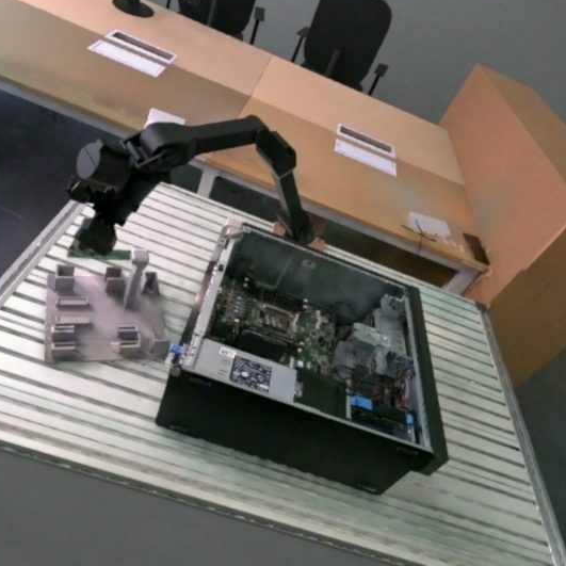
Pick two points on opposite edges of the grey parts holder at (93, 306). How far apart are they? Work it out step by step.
Actual span ~ 21.9 cm
Edge pixels: (45, 309), (161, 303)
Span in the image = sqrt((161 - 45)**2 + (309 - 303)**2) = 116 px
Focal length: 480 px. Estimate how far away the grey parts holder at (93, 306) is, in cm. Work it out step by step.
Distance from the camera = focal length * actual span / span in the image = 480 * 21.9 / 116 = 90.6 cm
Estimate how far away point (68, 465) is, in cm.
74.7
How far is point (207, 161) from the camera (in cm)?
164.6
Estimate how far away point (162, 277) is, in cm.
106.8
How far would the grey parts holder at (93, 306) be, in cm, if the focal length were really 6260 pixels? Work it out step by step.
Distance from the camera = focal length * actual span / span in the image = 6260 * 21.9 / 116 = 1181.8 cm
